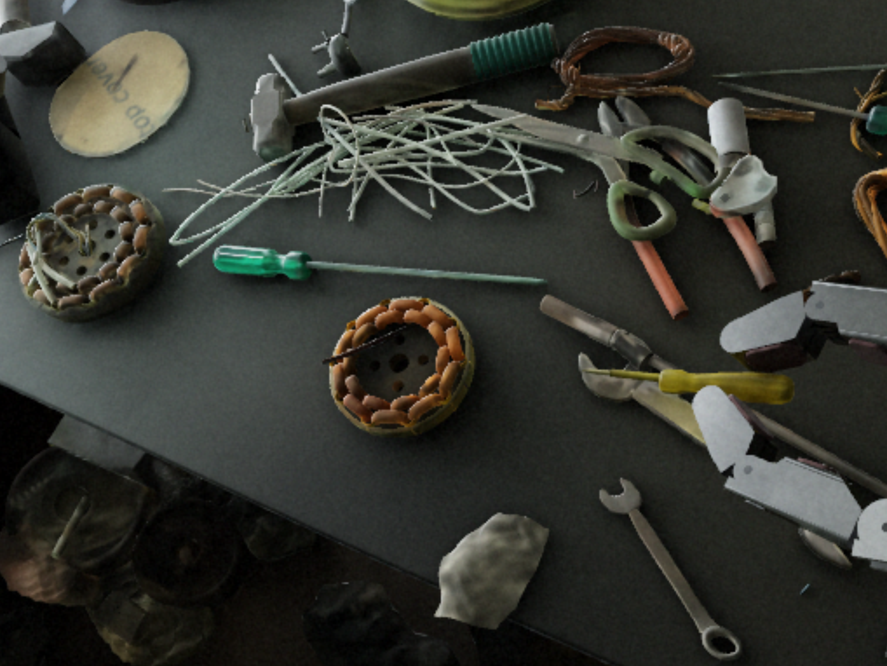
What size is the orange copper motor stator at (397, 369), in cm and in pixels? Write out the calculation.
True size ≈ 11.2 cm
Edges: (339, 409), (464, 326)
Size in the image = √((464 − 339)² + (409 − 326)²) = 150 px
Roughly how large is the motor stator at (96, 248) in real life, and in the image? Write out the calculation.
True size ≈ 13.4 cm
Edges: (26, 299), (155, 207)
Size in the image = √((155 − 26)² + (299 − 207)²) = 158 px
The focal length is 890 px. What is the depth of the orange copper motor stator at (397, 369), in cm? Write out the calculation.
Depth = focal length × true size / size in the image = 890 × 11.2 / 150 = 66.5 cm
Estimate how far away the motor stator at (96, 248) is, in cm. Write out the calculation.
Depth = focal length × true size / size in the image = 890 × 13.4 / 158 = 75.5 cm
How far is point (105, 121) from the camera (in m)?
0.851
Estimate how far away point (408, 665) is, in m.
1.306
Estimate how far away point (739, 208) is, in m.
0.647
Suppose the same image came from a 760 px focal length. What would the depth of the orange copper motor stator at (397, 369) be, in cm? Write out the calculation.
Depth = focal length × true size / size in the image = 760 × 11.2 / 150 = 56.7 cm
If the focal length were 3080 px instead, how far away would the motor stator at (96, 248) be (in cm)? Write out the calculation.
Depth = focal length × true size / size in the image = 3080 × 13.4 / 158 = 261.2 cm
